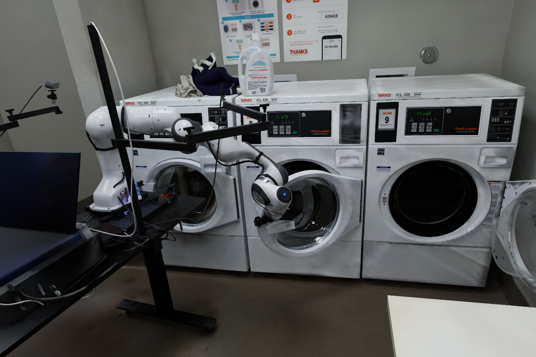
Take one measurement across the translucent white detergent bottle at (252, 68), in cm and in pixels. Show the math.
Physical size ≈ 18.8 cm
Edges: (238, 69), (273, 67)
Apparent size = sqrt((273 - 238)^2 + (69 - 67)^2) = 35 px
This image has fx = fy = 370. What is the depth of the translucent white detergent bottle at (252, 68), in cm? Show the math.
Distance = focal length * physical size / apparent size = 370 * 18.8 / 35 = 198.7 cm
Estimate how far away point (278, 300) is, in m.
2.196
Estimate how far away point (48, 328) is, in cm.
209.1
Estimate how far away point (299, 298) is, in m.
2.204
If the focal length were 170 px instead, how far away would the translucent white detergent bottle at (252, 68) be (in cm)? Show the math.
Distance = focal length * physical size / apparent size = 170 * 18.8 / 35 = 91.3 cm
